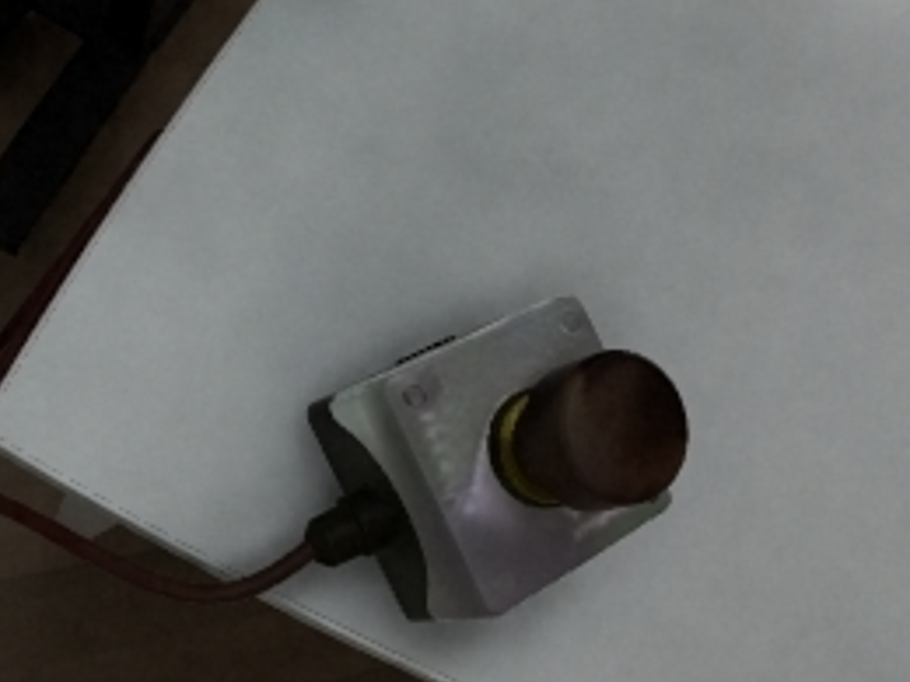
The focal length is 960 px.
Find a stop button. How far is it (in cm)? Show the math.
Position in the image: (530, 484)
Endpoints: (434, 346), (549, 586)
Size in the image = sqrt((549 - 434)^2 + (586 - 346)^2) = 266 px
Real size: about 7.5 cm
Distance = focal length * real size / size in the image = 960 * 7.5 / 266 = 27.1 cm
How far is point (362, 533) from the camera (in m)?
0.28
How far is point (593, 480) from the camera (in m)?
0.22
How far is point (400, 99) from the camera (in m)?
0.35
